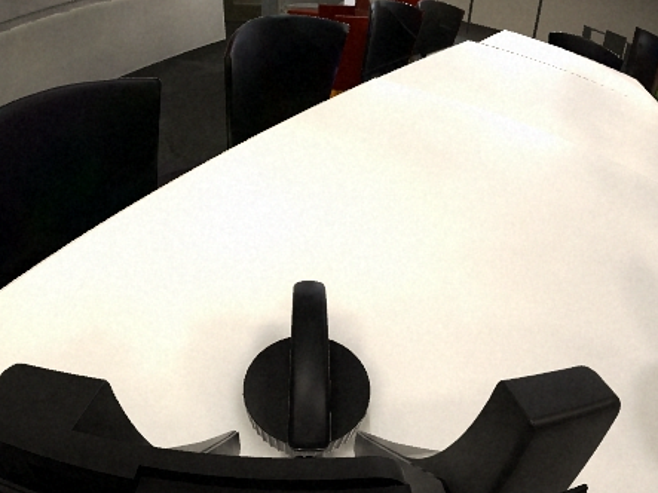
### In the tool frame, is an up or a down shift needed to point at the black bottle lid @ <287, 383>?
down

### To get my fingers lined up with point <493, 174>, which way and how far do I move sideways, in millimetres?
232 millimetres right

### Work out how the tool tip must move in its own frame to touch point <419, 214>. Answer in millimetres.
114 millimetres right, then 30 millimetres up, then 224 millimetres forward

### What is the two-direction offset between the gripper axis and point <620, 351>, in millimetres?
253 millimetres right, then 31 millimetres down

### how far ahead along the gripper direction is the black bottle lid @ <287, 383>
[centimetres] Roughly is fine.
5 centimetres

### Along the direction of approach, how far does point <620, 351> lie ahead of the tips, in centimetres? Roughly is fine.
6 centimetres

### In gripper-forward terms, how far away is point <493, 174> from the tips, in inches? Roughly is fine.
12 inches

